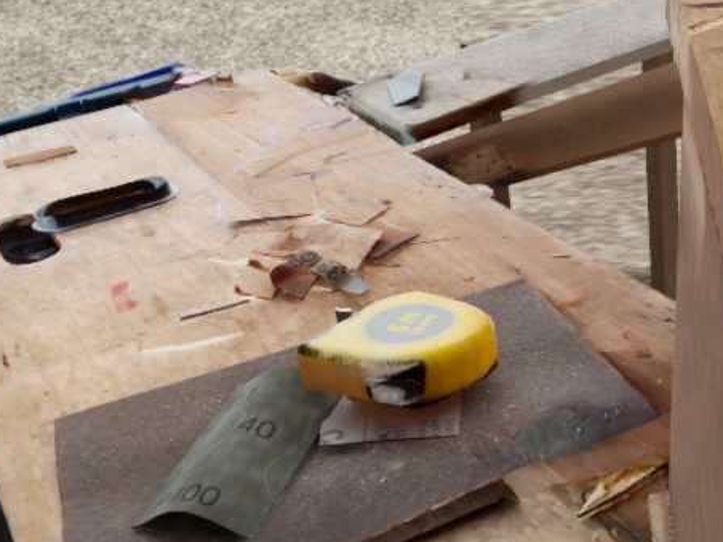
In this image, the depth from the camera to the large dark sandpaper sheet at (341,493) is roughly 526 millimeters.
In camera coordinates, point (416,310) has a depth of 591 millimeters.
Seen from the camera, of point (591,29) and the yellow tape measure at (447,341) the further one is point (591,29).
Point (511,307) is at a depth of 663 millimeters.
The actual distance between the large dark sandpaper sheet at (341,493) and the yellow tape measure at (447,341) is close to 89 millimeters.
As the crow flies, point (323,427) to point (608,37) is 1128 millimeters.
